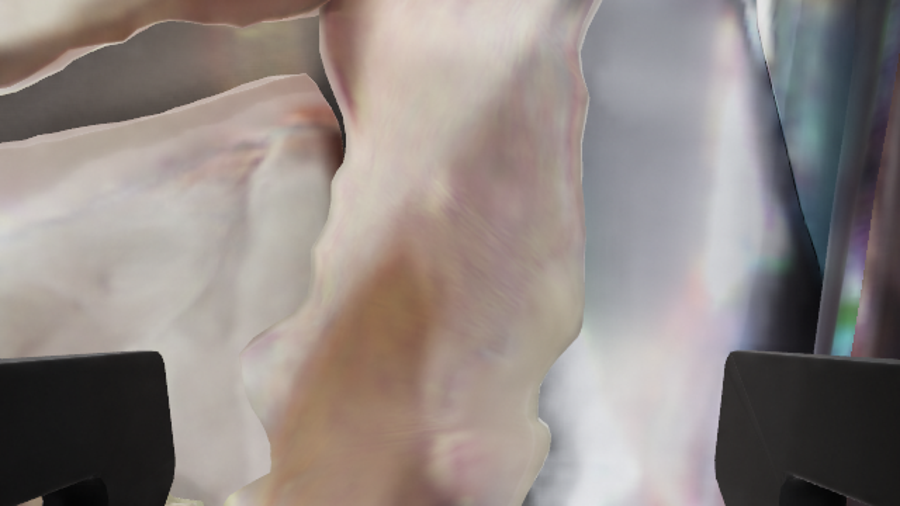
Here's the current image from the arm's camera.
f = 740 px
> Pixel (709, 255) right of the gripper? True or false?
true
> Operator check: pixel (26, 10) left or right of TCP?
left
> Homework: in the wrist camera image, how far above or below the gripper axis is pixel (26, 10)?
up: 4.2 centimetres
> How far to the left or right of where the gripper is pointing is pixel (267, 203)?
left: 3.2 centimetres
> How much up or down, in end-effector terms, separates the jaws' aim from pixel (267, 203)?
up: 0.9 centimetres
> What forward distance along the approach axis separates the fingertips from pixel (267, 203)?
about 6.1 centimetres
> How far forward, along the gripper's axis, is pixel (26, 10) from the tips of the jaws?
about 5.4 centimetres
